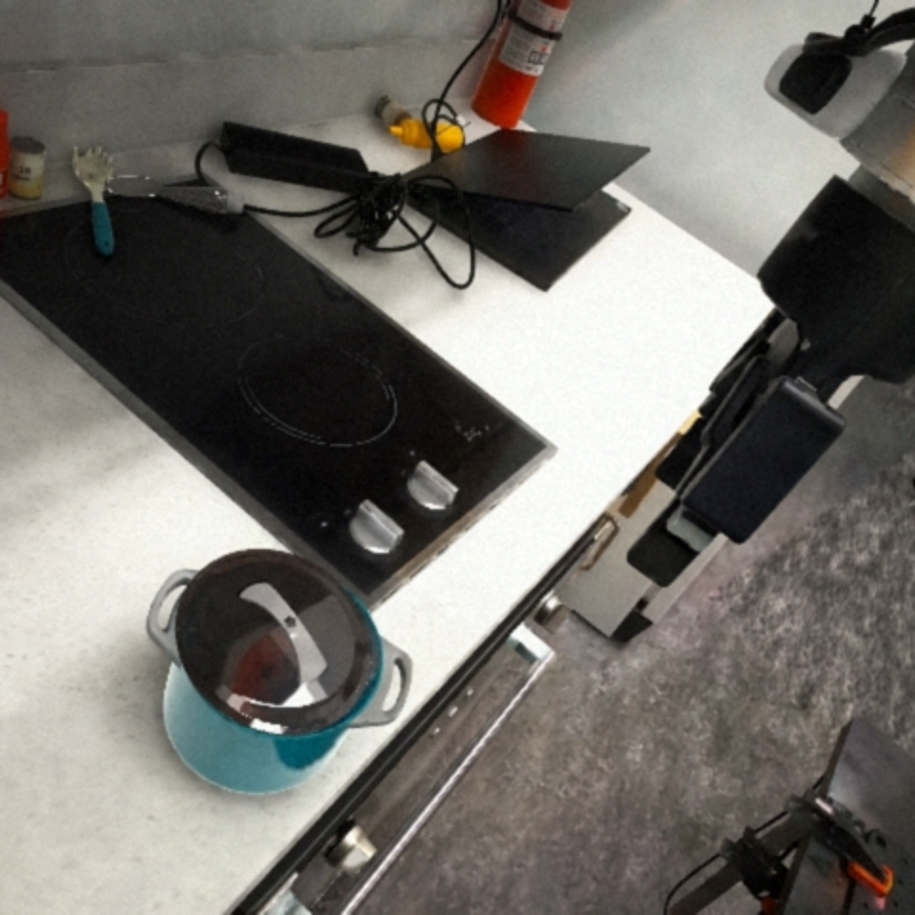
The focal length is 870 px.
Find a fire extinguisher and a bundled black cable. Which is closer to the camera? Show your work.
Fire extinguisher: pixel (502, 100), depth ≈ 137.1 cm
Bundled black cable: pixel (374, 231), depth ≈ 95.6 cm
Compare the depths: 95.6 < 137.1
Answer: bundled black cable
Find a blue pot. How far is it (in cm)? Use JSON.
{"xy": [191, 732], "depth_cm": 46.6}
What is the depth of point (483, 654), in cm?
81.5
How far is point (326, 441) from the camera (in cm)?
72.5
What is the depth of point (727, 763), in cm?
182.3
